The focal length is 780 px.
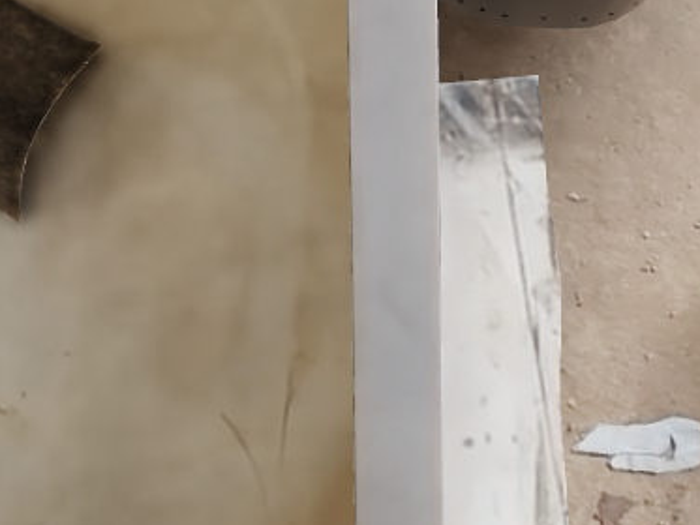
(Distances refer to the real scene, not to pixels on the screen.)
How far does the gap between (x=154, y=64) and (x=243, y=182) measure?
70mm

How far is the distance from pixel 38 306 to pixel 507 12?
0.538m

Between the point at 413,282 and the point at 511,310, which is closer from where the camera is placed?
the point at 413,282

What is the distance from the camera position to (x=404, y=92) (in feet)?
0.508

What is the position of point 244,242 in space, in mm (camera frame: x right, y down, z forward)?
(-50, -9, 378)

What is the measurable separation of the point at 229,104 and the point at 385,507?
0.264m

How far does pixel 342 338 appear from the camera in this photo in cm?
37.4

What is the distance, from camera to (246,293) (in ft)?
1.240

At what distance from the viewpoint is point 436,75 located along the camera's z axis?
154 millimetres

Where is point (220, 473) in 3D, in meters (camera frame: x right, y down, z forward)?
(-0.062, 0.102, 0.379)

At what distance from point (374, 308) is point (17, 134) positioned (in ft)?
0.853

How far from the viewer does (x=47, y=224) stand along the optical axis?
38.7 centimetres

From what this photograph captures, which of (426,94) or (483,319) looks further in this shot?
(483,319)

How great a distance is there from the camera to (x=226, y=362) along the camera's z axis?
37.9 cm

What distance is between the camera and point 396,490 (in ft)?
0.507

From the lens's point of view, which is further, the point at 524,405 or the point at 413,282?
the point at 524,405

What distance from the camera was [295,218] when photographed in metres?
0.376
